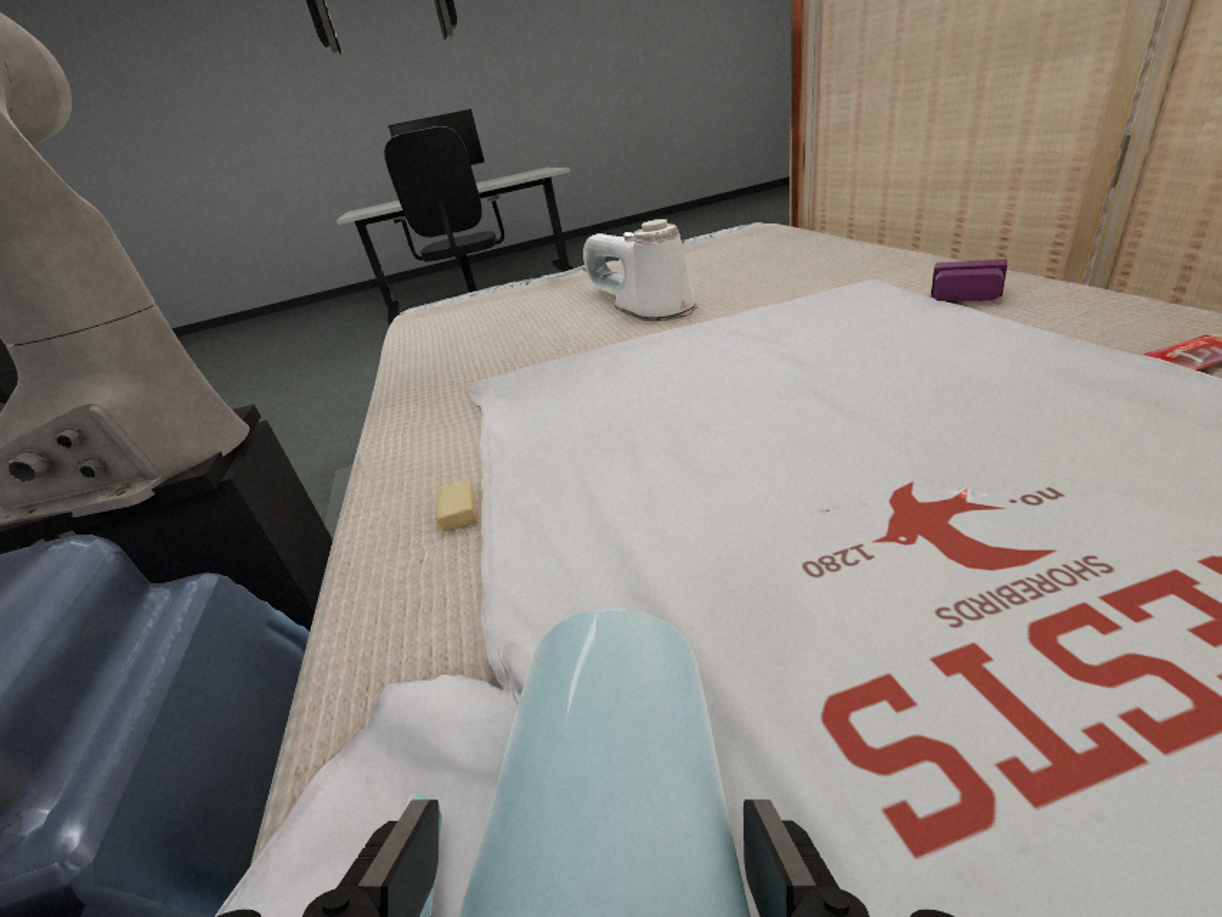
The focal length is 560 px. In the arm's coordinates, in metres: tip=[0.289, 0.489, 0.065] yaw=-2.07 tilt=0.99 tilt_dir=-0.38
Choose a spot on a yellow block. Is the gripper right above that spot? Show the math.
Yellow block: at (457, 495)
Going straight down, the gripper lands at: (616, 887)
Gap right in the image ~ -0.107 m
Gap up in the image ~ 0.241 m
Image right, in the arm's axes = (cos(yaw), sin(yaw)) = (cos(-2.07), sin(-2.07)) = (-0.479, -0.878)
Image up, in the arm's axes = (-sin(yaw), cos(yaw)) = (0.878, -0.479)
Move = gap right * image right + gap up * image up = -0.107 * (-0.479, -0.878) + 0.241 * (0.878, -0.479) = (0.263, -0.021) m
Goal = tip + move = (0.289, 0.489) + (0.263, -0.021) = (0.552, 0.468) m
Length of the move = sqrt(0.263**2 + (-0.021)**2) = 0.264 m
Lined up (within 0.02 m)? 0.264 >= 0.02, so no
